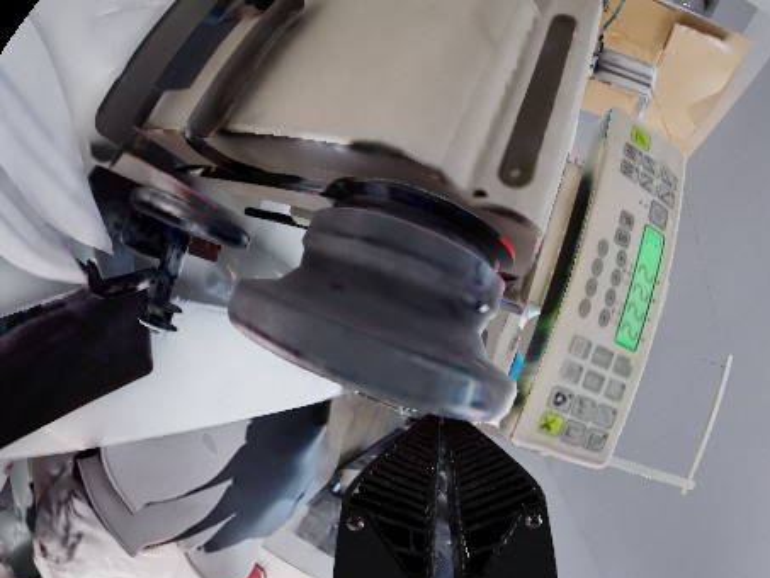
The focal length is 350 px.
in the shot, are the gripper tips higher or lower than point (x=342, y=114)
Lower
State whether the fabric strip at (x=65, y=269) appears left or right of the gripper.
Left
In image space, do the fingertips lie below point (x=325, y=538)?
No
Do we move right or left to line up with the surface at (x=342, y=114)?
Left
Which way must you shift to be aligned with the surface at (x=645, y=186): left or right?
Right
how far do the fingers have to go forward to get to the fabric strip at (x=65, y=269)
10 mm
